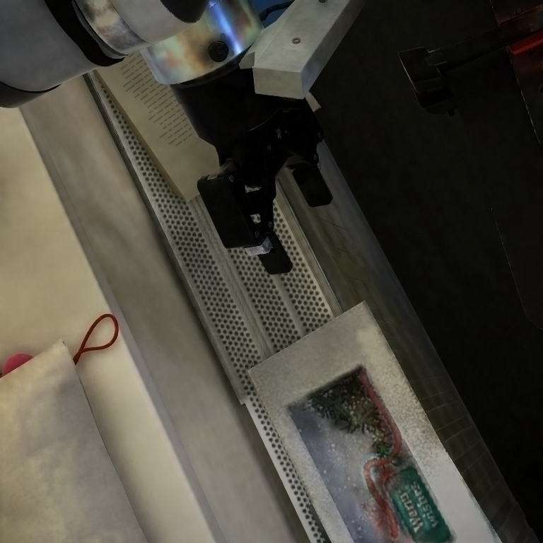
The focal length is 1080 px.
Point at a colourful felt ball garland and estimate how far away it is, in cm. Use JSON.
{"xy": [107, 345], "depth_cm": 75.3}
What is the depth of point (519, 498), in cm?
139.0
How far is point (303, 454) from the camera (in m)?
0.92
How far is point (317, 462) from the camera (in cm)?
91.3
